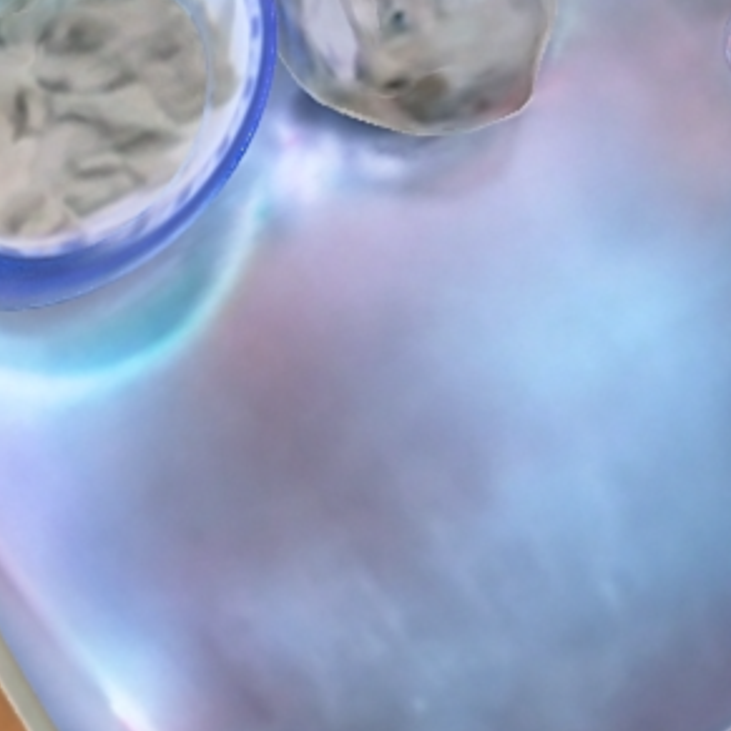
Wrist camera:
what depth is pixel (214, 144) at
Answer: 25.1 centimetres.
How much distance separates the camera from pixel (172, 21)?
Answer: 24.9 centimetres.
Camera-to-pixel (74, 36) range?
Answer: 23.6 centimetres.
Is pixel (23, 76) out past 20 centimetres from the camera?
Answer: Yes.
What's the depth to pixel (54, 3)?
Answer: 24.3 centimetres.
Distance from pixel (54, 3) to pixel (214, 144)?
Answer: 9.2 centimetres.
